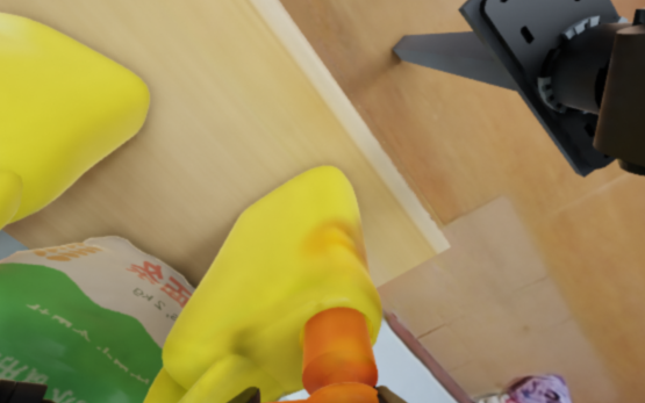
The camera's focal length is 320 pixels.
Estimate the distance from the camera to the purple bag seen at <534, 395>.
The purple bag seen at <534, 395> sits about 1.501 m away.

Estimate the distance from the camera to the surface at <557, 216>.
The surface at <557, 216> sits about 1.142 m away.

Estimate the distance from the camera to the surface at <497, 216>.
The surface at <497, 216> sits about 1.145 m away.

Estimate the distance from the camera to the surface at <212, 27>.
The surface at <212, 27> sits about 0.274 m away.

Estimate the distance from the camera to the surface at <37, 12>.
The surface at <37, 12> sits about 0.271 m away.

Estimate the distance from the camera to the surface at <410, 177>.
The surface at <410, 177> sits about 1.082 m away.

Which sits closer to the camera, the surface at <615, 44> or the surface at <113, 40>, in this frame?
The surface at <615, 44> is closer to the camera.

